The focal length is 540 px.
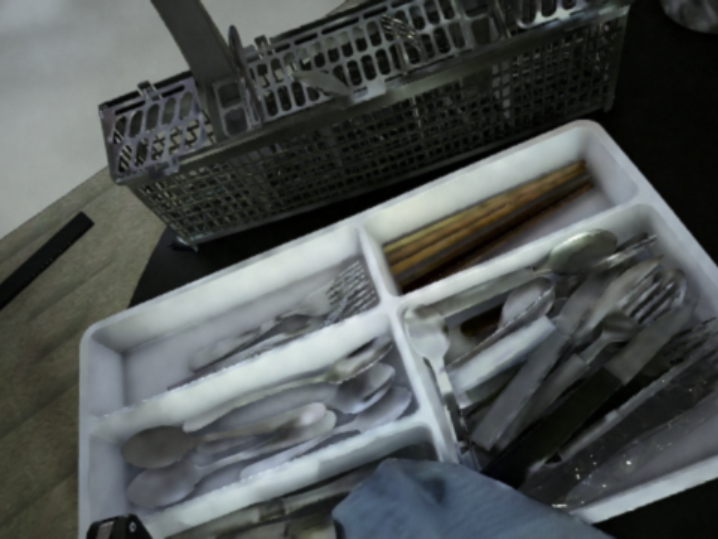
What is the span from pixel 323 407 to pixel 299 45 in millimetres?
301

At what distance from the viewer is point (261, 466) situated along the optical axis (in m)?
0.44

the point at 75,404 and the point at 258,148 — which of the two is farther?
the point at 75,404

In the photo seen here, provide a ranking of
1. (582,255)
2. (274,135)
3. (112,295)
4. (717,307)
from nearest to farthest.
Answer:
(717,307)
(582,255)
(274,135)
(112,295)

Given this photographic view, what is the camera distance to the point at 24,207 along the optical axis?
74.19 inches

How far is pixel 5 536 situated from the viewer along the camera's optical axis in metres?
1.29

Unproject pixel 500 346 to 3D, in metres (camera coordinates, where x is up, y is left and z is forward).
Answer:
(-0.058, -0.107, 0.413)

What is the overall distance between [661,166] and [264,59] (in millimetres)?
359

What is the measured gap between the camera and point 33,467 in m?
1.36

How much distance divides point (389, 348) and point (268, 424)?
119mm

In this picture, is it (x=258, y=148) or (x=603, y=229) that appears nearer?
(x=603, y=229)

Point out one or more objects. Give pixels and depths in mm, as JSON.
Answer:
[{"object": "chopstick", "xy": [471, 229], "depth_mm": 488}, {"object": "transparent plastic wrapper", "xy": [582, 481], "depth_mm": 345}, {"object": "grey knife", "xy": [479, 433], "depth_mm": 370}, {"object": "grey spoon", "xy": [578, 256], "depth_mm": 427}, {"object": "grey dishwasher cutlery basket", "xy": [135, 113], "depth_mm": 500}]

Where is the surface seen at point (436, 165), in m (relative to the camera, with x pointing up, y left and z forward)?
(0.101, -0.075, 0.531)

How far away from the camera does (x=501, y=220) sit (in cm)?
49.2

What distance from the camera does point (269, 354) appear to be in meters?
0.44

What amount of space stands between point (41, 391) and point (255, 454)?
1.30 metres

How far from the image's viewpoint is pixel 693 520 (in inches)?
13.71

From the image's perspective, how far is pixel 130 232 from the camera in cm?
168.0
